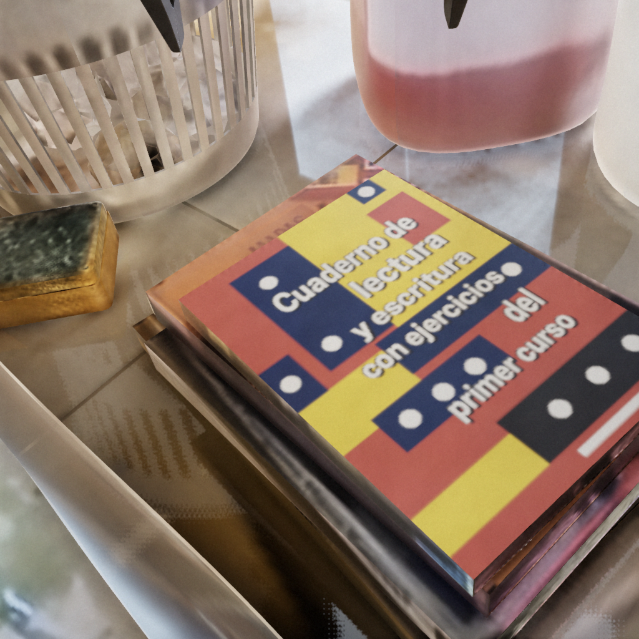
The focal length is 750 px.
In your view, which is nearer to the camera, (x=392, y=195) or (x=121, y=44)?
(x=392, y=195)

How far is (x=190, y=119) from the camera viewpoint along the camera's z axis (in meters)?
0.489

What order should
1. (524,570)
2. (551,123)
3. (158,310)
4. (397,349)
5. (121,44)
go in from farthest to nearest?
(551,123) > (121,44) > (158,310) > (397,349) > (524,570)

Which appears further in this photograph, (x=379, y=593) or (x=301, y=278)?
(x=301, y=278)

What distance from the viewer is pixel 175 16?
0.274 meters

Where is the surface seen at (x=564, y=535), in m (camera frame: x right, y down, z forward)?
(0.083, 0.073, 0.252)

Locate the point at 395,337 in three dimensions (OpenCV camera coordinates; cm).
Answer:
(2.9, 0.7, 27.9)

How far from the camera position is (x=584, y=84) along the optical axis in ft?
1.475

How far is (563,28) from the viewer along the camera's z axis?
1.377ft

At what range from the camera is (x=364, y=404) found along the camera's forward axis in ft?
0.853

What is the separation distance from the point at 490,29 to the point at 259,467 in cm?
27.7

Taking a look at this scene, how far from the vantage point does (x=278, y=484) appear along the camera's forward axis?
29.4cm

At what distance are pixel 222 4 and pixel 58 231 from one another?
160mm

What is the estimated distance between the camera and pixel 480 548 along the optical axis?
0.220 metres

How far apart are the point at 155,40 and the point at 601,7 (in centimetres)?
24.7

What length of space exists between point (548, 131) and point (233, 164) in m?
0.204

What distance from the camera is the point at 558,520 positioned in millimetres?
236

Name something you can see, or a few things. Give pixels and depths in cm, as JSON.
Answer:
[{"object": "book", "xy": [522, 361], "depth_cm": 26.4}]
